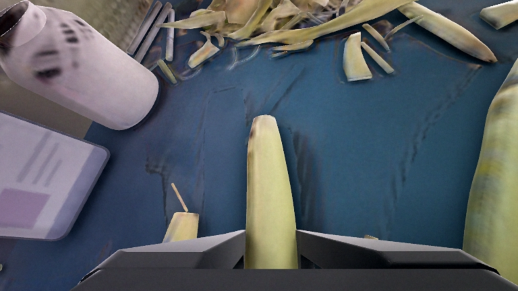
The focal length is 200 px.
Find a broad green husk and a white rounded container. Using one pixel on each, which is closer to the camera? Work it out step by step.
Broad green husk: at (267, 221), depth ≈ 10.3 cm
White rounded container: at (41, 40), depth ≈ 12.9 cm
Depths: 10.3 < 12.9
Closer to the camera: broad green husk
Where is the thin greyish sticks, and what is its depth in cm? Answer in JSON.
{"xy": [143, 29], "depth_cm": 24.6}
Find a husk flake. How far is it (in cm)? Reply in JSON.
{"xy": [351, 63], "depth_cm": 14.1}
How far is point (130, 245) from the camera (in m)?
0.148
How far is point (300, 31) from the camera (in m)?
0.166
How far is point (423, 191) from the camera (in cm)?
10.5
